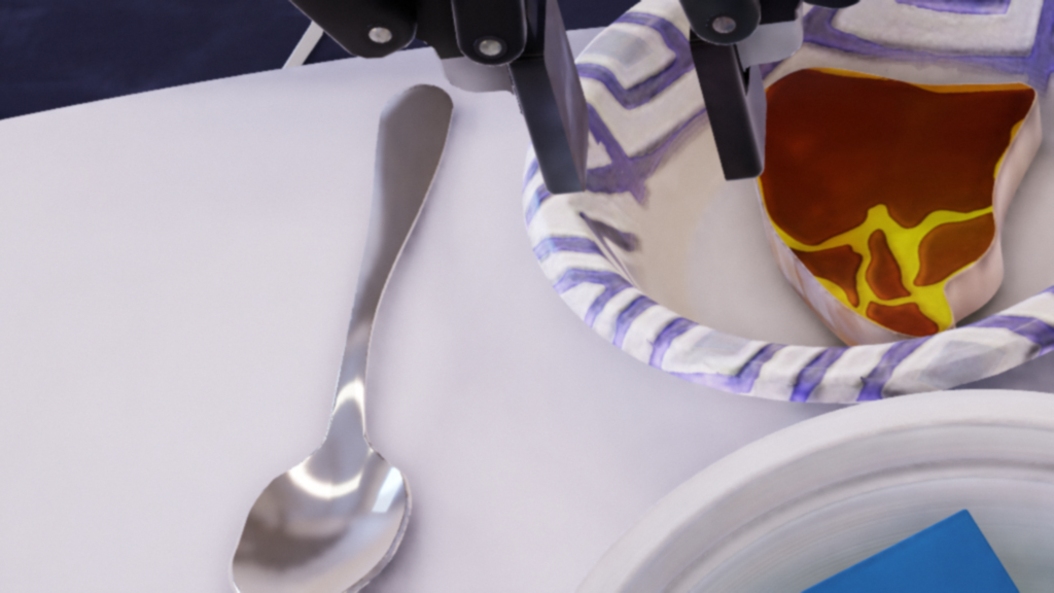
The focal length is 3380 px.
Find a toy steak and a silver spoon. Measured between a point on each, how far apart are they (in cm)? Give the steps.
Toy steak: at (846, 171), depth ~ 75.4 cm
Silver spoon: at (304, 512), depth ~ 73.9 cm
Difference across the image ~ 14.1 cm
Depth difference = 75.4 - 73.9 = 1.5 cm
Distance = sqrt(difference across the image**2 + depth difference**2) = sqrt(14.1**2 + 1.5**2) = 14.2 cm
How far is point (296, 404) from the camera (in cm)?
76.7
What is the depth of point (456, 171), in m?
0.810
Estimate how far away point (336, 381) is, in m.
0.769
